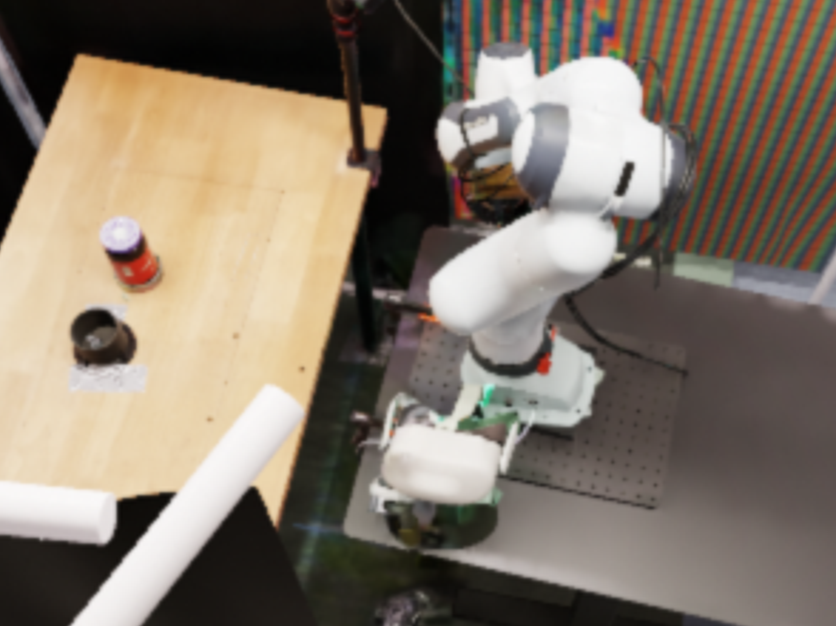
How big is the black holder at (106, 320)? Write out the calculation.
Real size ≈ 10.2 cm
Edges: (71, 337), (135, 337)
Size in pixels = 135 - 71 = 64 px
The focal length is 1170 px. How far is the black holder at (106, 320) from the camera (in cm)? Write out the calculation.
Depth = focal length · real size / size in pixels = 1170 · 10.2 / 64 = 186.5 cm
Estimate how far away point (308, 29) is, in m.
2.239
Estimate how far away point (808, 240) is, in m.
2.843
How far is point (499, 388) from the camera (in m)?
1.876
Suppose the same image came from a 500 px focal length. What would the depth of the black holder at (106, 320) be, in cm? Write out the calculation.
Depth = focal length · real size / size in pixels = 500 · 10.2 / 64 = 79.7 cm
